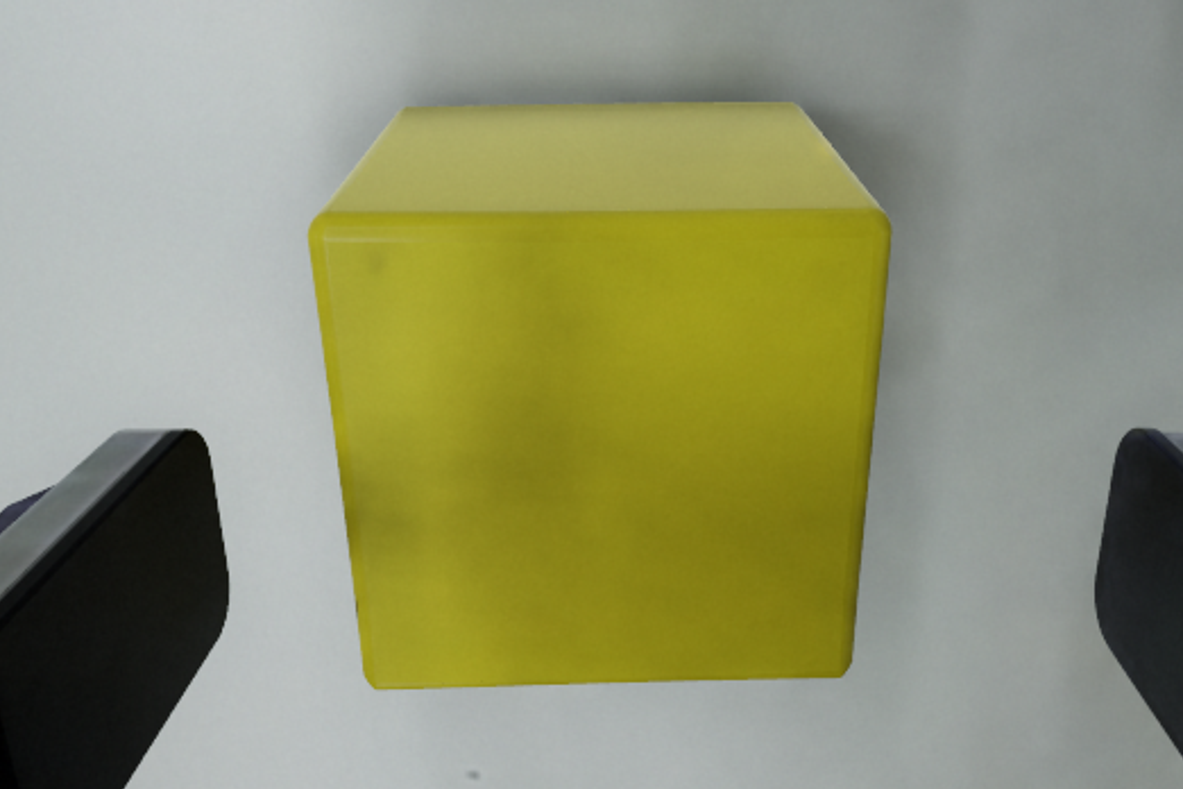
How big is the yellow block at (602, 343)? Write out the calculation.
True size ≈ 6.3 cm
Endpoints: (596, 104), (611, 682)
Apparent size = √((611 - 596)² + (682 - 104)²) = 578 px
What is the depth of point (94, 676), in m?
0.083
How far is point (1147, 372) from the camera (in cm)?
15.4
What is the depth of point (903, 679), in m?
0.174
